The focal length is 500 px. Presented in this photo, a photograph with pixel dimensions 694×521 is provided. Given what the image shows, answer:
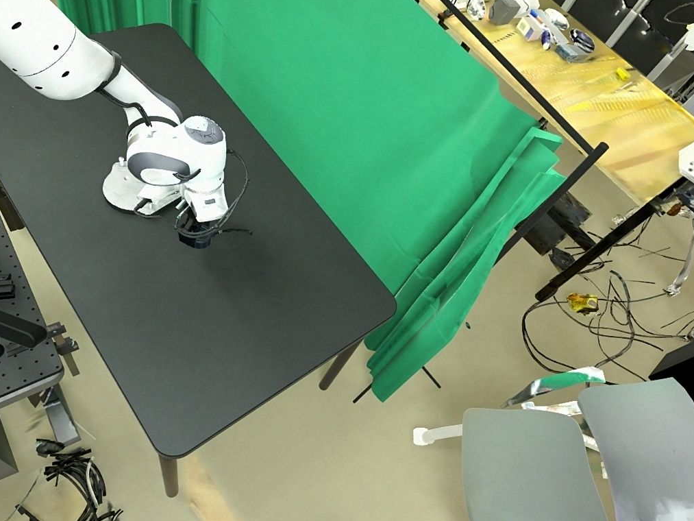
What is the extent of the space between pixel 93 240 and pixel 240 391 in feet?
1.698

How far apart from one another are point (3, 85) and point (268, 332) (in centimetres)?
102.8

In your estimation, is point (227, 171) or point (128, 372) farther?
point (227, 171)

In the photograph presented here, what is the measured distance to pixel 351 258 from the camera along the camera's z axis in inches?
55.10

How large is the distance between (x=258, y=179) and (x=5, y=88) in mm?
732

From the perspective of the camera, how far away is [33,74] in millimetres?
707

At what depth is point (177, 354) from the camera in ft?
3.695

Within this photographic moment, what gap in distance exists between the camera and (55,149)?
132.8 cm

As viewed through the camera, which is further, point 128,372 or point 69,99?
point 128,372

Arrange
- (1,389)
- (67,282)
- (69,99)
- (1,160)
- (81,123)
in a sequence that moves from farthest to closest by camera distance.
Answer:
(81,123) > (1,160) > (67,282) > (1,389) > (69,99)

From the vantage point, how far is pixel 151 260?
1232 millimetres

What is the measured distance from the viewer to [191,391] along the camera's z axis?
3.586 feet

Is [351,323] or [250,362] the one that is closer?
[250,362]

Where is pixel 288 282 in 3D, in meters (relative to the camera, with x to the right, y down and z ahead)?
(-0.153, 0.058, 1.303)

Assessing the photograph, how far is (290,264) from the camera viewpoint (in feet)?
4.379

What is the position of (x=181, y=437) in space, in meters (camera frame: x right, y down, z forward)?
(-0.343, 0.367, 1.038)

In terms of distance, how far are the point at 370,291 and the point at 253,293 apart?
0.315 m

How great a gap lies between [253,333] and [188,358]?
0.157 m

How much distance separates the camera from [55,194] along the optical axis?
4.125ft

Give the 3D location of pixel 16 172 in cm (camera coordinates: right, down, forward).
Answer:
(-83.2, -22.1, 126.0)

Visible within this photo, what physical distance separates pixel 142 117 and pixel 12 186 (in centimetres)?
54.5

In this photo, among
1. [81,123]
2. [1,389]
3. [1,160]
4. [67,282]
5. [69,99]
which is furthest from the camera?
[81,123]

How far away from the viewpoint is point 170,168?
917 mm
